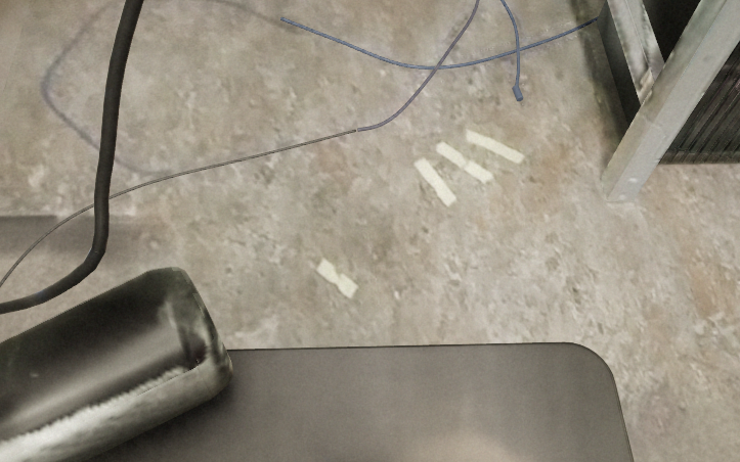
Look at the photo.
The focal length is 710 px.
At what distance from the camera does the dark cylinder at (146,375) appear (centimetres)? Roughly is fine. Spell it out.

twenty-three centimetres

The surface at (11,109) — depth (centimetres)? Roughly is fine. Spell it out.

one hundred twenty-eight centimetres

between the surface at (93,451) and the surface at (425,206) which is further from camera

the surface at (425,206)

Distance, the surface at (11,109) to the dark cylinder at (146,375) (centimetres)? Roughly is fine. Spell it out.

one hundred twenty-two centimetres

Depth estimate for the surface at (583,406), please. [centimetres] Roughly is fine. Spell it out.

twenty-eight centimetres

